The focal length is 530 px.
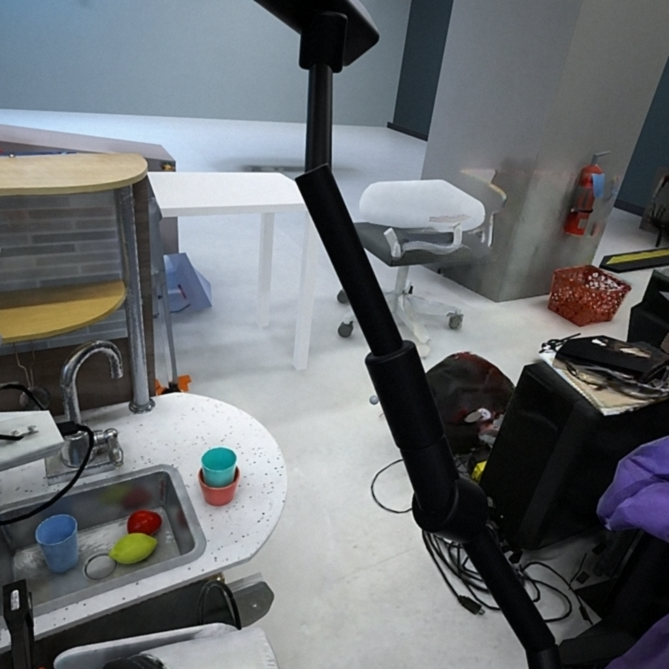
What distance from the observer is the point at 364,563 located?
4.434 ft

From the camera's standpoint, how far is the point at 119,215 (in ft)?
2.411

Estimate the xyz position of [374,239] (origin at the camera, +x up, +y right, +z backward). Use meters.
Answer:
(0.403, 0.170, -2.238)

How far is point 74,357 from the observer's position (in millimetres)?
710

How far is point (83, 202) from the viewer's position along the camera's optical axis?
722 mm

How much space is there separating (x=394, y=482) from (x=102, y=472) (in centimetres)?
101.6

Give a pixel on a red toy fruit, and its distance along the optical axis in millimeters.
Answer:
(152, 522), 762 millimeters

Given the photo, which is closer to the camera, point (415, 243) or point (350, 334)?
point (415, 243)

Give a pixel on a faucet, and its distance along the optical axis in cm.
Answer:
[70, 404], 72.5 cm

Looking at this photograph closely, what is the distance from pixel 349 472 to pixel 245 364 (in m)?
0.678

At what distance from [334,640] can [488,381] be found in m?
0.834

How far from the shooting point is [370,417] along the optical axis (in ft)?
6.184

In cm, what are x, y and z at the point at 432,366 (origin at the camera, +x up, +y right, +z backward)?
(-13.4, 41.4, -223.7)

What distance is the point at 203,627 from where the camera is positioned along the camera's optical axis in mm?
322

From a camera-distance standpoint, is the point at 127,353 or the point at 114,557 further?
the point at 127,353

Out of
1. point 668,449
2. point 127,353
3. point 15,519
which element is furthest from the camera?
point 668,449

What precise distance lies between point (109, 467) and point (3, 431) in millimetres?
364

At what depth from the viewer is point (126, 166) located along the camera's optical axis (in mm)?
687

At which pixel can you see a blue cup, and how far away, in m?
(61, 556), 0.689 m

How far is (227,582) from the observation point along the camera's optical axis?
1263 millimetres

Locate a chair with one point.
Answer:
[411, 239]

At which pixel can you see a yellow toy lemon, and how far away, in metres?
(138, 549), 0.718 metres
